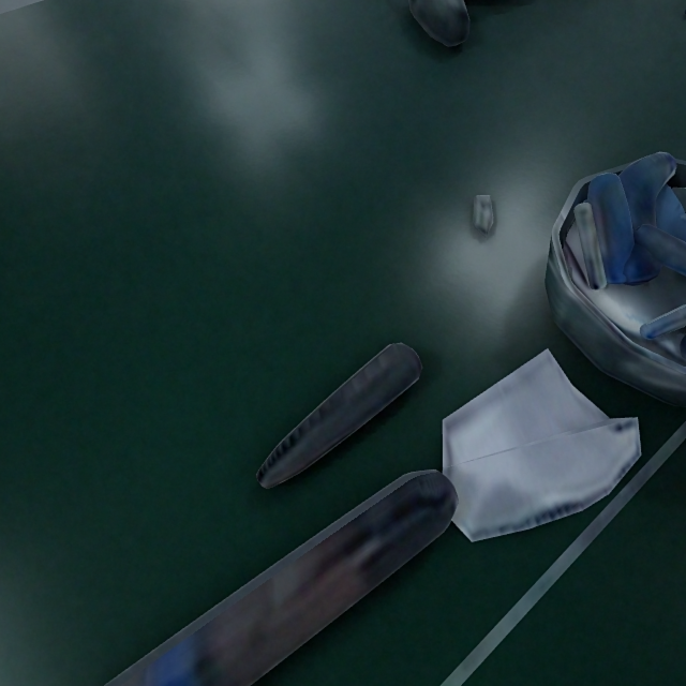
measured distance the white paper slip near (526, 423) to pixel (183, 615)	18.7 cm
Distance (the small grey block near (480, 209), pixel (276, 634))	26.6 cm
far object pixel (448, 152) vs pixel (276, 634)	pixel (448, 152)
